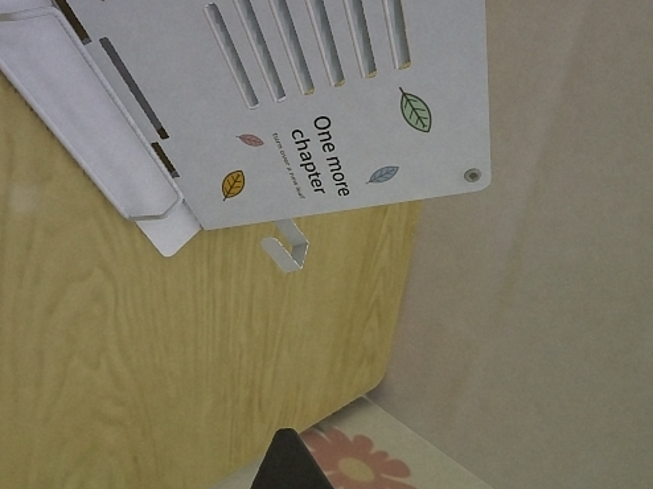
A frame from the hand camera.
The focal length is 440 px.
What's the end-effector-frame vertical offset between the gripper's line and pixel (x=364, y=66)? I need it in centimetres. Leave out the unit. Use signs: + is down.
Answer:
-9.8
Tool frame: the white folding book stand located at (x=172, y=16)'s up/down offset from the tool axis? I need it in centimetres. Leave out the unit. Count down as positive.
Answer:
-11.9
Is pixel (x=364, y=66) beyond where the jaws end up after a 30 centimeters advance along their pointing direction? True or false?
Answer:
False
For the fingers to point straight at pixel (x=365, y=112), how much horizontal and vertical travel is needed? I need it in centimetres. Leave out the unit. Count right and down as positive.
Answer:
(+4.5, -7.8)
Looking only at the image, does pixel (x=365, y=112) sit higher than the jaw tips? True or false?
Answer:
True
